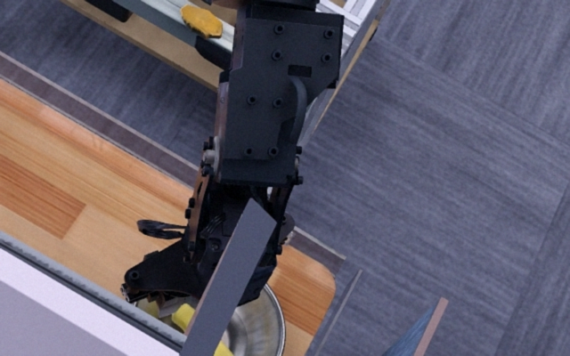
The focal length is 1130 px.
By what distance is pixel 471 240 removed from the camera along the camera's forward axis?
4.977 ft

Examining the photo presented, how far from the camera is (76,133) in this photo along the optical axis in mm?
773

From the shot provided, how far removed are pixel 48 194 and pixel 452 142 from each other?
3.028ft

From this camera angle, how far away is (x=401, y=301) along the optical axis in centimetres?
145.1

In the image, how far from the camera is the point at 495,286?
58.85 inches

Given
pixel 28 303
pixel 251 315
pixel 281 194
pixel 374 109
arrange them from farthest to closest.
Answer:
pixel 374 109
pixel 251 315
pixel 281 194
pixel 28 303

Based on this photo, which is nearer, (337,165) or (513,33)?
(337,165)

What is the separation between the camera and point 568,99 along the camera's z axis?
1.666 metres

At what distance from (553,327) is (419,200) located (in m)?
0.244

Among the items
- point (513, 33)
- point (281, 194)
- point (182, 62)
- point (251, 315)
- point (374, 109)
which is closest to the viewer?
point (281, 194)

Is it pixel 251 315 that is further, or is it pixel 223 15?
pixel 223 15

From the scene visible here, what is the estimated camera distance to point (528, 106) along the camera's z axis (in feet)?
5.388

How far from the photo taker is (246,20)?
50.9 centimetres

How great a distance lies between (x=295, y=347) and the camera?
0.742m

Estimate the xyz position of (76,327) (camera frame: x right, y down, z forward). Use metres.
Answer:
(-0.054, 0.039, 0.290)

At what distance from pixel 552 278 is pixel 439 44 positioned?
0.380 metres

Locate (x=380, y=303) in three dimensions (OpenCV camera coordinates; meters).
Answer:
(0.122, 0.161, 1.442)

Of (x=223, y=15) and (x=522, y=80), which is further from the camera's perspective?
(x=522, y=80)

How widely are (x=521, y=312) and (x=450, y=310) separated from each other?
100 mm

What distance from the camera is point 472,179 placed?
1562mm

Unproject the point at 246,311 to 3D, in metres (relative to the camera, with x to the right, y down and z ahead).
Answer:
(-0.025, 0.087, 0.735)

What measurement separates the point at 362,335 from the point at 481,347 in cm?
16.0

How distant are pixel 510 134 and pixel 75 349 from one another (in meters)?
1.366
